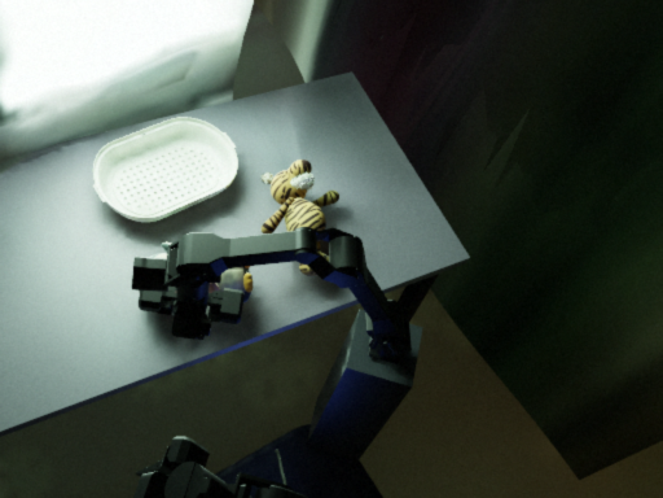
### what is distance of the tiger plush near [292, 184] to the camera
Roughly 1.69 m.

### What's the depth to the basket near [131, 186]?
1.70 m, roughly.

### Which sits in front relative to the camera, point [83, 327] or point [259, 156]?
Point [83, 327] is in front.

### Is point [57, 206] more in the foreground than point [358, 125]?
yes

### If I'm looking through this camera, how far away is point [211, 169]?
It's 1.77 m away.

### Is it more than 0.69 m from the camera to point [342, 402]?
yes

